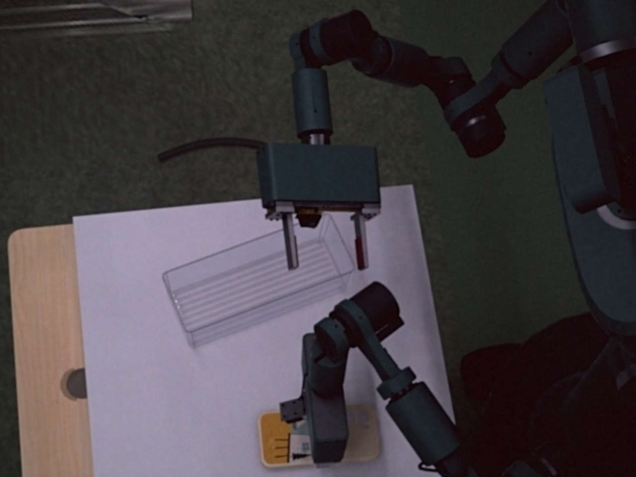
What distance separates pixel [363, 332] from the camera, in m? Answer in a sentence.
From the viewpoint of this photo, pixel [363, 332] is 1.97 meters away.
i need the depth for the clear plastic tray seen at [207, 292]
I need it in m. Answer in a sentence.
From the lens, the clear plastic tray seen at [207, 292] is about 2.32 meters away.
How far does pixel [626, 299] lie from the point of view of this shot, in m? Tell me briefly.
The distance from the camera to pixel [626, 299] is 1.76 meters.
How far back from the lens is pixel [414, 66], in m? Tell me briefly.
The depth of pixel [414, 66] is 2.18 meters.
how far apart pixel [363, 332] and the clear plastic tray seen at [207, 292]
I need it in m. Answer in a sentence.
A string stretched from pixel [363, 332] to the clear plastic tray seen at [207, 292] would measure 0.41 meters.
